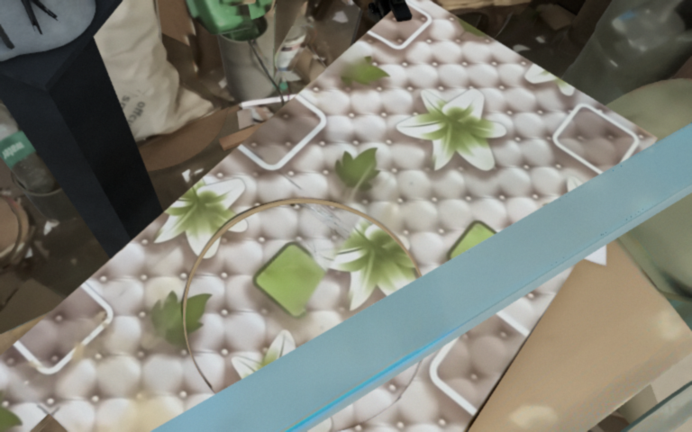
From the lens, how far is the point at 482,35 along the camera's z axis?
0.803 meters

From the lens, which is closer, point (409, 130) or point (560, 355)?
point (560, 355)

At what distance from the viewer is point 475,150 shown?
71.3 centimetres

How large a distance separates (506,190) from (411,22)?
0.912 ft

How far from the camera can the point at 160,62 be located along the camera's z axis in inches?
64.68

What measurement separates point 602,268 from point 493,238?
33.6 cm

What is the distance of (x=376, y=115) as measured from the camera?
2.370 feet

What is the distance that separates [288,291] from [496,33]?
4.696 ft

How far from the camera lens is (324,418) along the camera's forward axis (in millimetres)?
382

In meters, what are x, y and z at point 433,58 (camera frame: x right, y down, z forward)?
(0.117, -0.211, 0.775)

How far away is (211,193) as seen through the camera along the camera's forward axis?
2.135 feet

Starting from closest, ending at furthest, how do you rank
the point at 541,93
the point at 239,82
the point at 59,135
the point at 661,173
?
the point at 661,173, the point at 541,93, the point at 59,135, the point at 239,82

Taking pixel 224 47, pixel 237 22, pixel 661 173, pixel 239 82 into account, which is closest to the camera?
pixel 661 173

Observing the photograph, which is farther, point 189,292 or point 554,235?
point 189,292

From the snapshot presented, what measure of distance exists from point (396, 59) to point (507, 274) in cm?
44.4

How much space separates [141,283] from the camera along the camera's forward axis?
596 millimetres

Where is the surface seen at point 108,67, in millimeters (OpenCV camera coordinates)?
(-619, -389, 1516)

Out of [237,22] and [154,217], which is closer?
[154,217]

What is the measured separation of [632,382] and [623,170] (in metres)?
0.292

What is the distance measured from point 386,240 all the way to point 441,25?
0.340 metres

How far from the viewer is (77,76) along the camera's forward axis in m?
0.859

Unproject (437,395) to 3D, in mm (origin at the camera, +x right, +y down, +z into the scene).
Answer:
(90, 178, 575)

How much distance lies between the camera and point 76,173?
3.400ft
